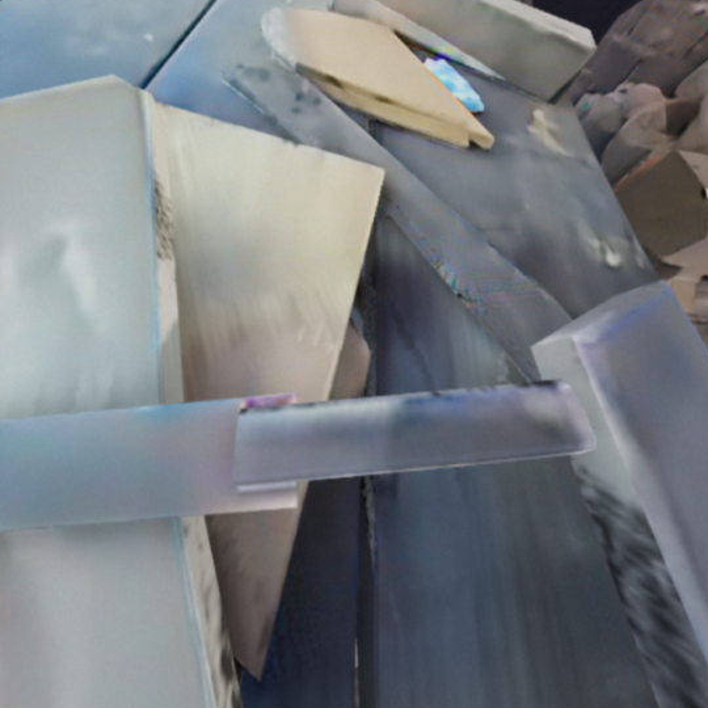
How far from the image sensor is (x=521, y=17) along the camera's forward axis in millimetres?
262

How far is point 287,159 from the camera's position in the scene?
17.7 cm

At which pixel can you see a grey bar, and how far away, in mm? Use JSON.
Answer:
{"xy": [645, 452], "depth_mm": 68}

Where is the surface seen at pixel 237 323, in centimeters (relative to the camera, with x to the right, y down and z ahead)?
(-5.4, -1.7, 13.2)

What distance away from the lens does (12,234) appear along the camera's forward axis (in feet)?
0.257

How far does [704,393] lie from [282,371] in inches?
4.56

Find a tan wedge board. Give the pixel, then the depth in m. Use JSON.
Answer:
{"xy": [373, 59], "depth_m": 0.260}

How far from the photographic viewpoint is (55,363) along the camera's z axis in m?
0.077

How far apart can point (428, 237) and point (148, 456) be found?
0.192m

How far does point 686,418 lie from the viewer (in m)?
0.071

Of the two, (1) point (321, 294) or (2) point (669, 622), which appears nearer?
(2) point (669, 622)

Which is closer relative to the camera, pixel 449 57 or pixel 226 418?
pixel 226 418

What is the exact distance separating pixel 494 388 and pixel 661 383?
31 millimetres

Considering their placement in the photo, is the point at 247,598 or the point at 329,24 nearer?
the point at 247,598

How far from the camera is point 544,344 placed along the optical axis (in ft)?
0.267

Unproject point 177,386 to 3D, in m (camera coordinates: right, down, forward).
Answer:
(-0.056, 0.008, 0.093)

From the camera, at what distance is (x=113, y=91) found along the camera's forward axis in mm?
93

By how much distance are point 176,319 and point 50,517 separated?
0.185 feet

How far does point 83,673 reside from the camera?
7.3cm

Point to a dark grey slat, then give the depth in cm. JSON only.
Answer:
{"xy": [413, 206], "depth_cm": 20.7}

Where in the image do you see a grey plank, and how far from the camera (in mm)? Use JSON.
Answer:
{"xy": [521, 30], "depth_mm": 271}
